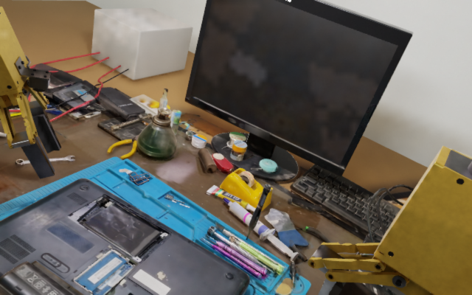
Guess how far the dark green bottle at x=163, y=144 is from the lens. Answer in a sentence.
The dark green bottle at x=163, y=144 sits about 79.7cm away.
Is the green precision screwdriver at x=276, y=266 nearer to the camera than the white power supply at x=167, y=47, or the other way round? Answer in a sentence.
The green precision screwdriver is closer.
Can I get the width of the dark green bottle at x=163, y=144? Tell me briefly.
Somewhere near 8.4cm.
